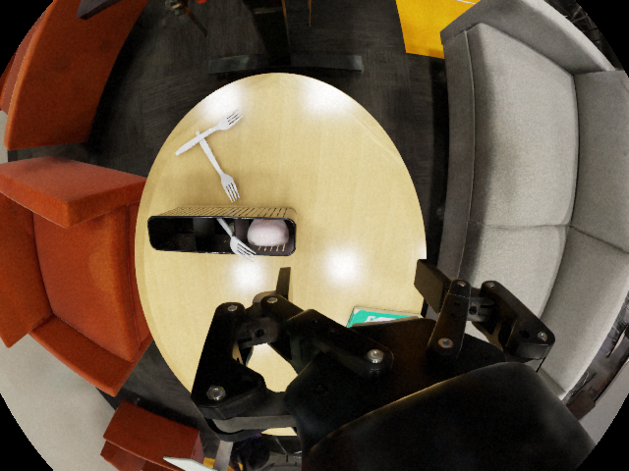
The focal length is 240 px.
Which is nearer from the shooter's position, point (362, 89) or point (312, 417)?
point (312, 417)

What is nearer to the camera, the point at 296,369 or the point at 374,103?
the point at 296,369

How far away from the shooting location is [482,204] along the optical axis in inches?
25.04

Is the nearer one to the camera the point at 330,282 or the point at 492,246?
the point at 330,282

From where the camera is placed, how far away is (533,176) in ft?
1.854

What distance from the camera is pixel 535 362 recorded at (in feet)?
0.198

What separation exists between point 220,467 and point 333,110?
1.606m

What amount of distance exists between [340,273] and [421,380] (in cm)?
45.4

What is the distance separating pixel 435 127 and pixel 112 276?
1425 mm

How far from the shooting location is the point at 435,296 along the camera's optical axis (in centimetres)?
12.9

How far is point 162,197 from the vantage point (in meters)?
0.445

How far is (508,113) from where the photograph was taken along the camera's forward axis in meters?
0.511

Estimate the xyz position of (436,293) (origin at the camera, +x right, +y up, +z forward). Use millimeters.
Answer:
(72, -35, 128)

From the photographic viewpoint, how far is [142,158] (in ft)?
2.982

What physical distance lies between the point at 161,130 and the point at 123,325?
2.790ft

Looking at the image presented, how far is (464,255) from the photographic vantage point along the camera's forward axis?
0.730 m

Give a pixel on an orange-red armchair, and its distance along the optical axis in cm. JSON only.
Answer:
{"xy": [92, 296], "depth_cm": 64.1}

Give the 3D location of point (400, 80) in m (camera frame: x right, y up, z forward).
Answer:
(0.371, 0.668, 0.853)
